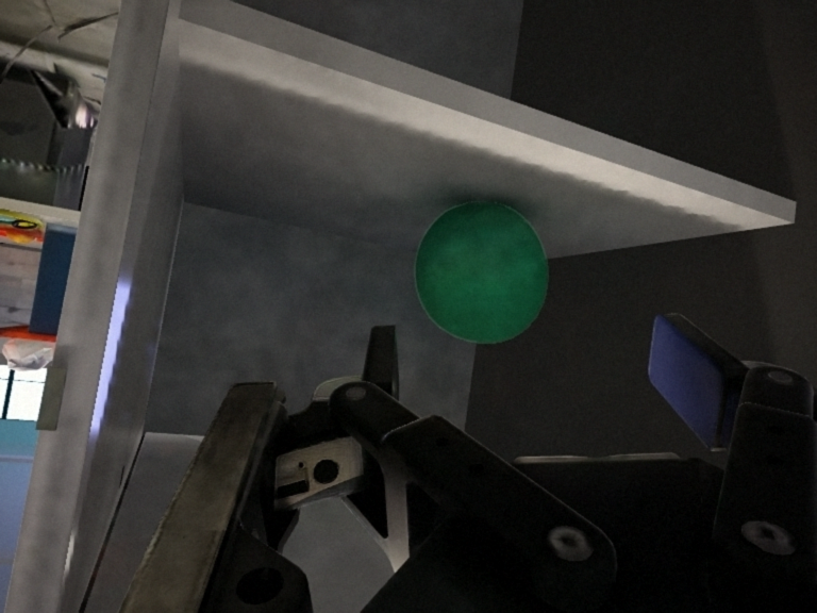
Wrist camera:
Operator: In order to align with the surface at (172, 411), should the arm translate left or right?
Robot: Left
Operator: How far are the fingers' ends from the surface at (433, 408)? Measure in metres.
Robot: 0.276 m
Operator: Please report the distance between the lens and the surface at (237, 142). Measure in metres.
Robot: 0.227 m
Operator: State whether the surface at (237, 142) appears left or right of the gripper.
Robot: Left
